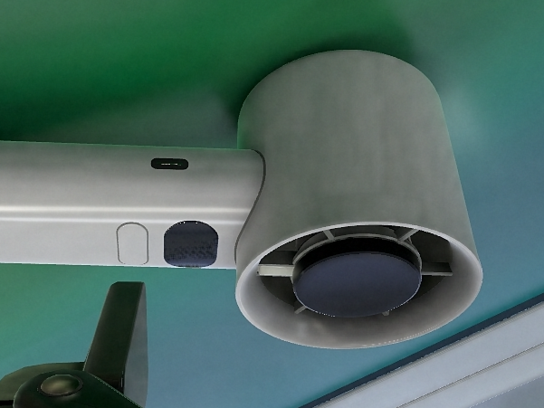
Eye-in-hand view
**Question:** Does the spot at (138, 11) fall at a range of less than 80 millimetres from the camera? (yes/no)
**Answer:** no

**Question:** At what distance from the camera does the spot at (202, 18) appear?
**Answer:** 206 millimetres

**Question:** Compared with the spot at (334, 249), is the spot at (17, 298) farther from the camera? (yes/no)
**Answer:** yes

